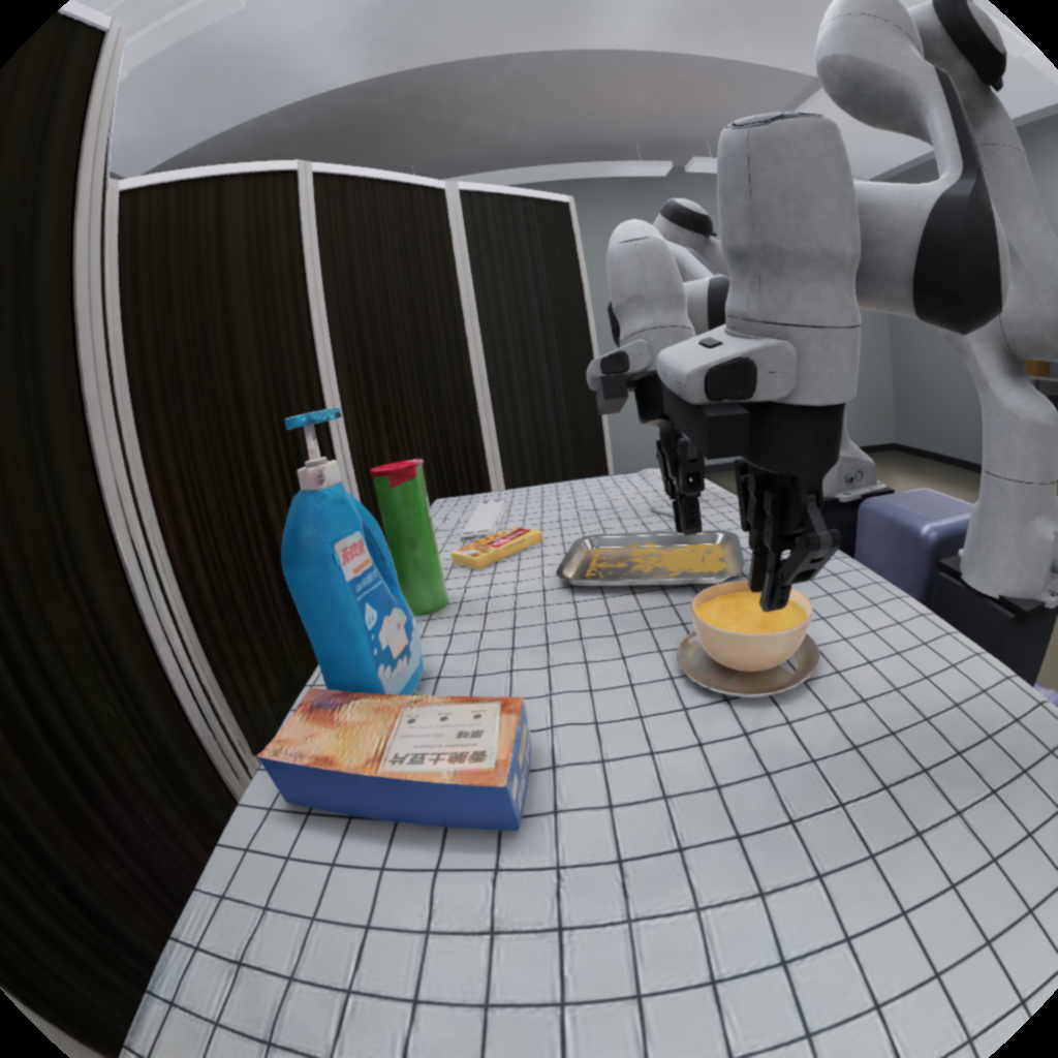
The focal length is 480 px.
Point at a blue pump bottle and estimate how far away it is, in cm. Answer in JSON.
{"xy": [343, 591], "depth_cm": 36.6}
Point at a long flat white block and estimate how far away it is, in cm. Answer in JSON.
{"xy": [488, 515], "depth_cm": 103.9}
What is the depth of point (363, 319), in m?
1.163
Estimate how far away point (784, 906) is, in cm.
18.2
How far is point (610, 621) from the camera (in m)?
0.544
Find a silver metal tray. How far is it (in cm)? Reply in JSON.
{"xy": [626, 550], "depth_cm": 74.9}
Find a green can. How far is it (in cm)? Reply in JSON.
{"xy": [398, 496], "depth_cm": 58.8}
